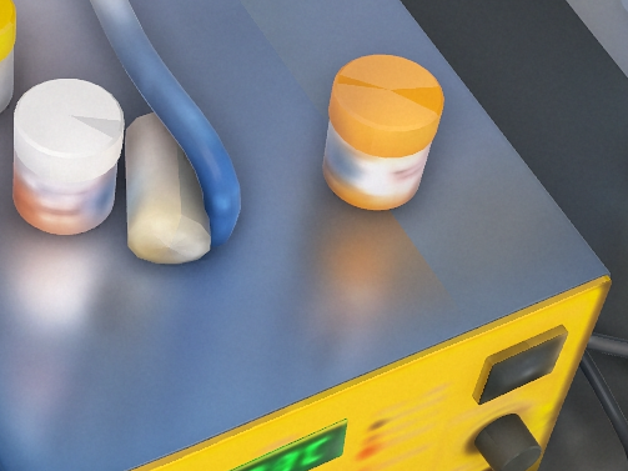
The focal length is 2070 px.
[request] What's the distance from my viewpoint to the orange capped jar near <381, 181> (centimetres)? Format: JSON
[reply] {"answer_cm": 60.9}
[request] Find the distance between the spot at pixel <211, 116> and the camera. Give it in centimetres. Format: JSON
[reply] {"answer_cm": 63.7}
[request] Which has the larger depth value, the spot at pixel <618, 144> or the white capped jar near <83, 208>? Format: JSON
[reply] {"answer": "spot at pixel <618, 144>"}
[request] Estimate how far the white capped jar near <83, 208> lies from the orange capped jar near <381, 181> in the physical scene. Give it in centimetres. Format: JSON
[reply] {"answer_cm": 8.8}
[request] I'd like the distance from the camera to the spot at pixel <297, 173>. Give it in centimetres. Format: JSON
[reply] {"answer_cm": 62.8}
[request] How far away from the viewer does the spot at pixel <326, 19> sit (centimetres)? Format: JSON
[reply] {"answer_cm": 66.9}
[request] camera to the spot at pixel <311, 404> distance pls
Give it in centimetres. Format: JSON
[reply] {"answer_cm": 57.8}
